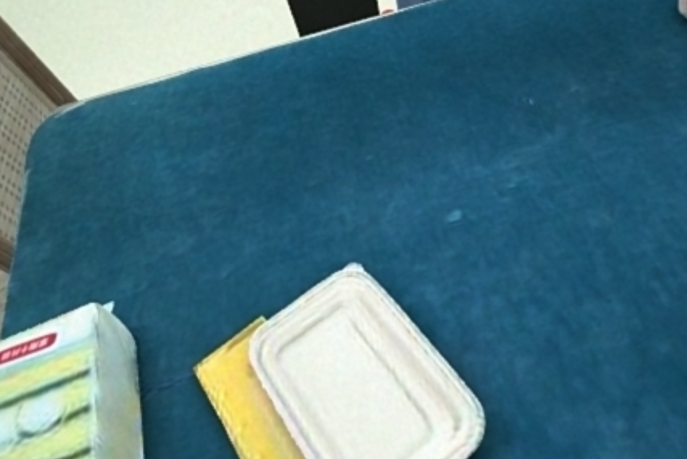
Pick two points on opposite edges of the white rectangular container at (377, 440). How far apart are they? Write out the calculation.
True span: about 12.8 cm
Opposite edges: (297, 447), (429, 341)
Span in the image = sqrt((429 - 297)^2 + (447 - 341)^2) = 169 px
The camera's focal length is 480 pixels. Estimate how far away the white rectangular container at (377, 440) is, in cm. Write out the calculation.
Distance = focal length * true span / span in the image = 480 * 12.8 / 169 = 36.4 cm
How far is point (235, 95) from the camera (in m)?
0.610
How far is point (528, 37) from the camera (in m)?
0.597
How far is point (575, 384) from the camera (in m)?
0.389
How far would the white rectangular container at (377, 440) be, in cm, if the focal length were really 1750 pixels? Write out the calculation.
Distance = focal length * true span / span in the image = 1750 * 12.8 / 169 = 132.5 cm
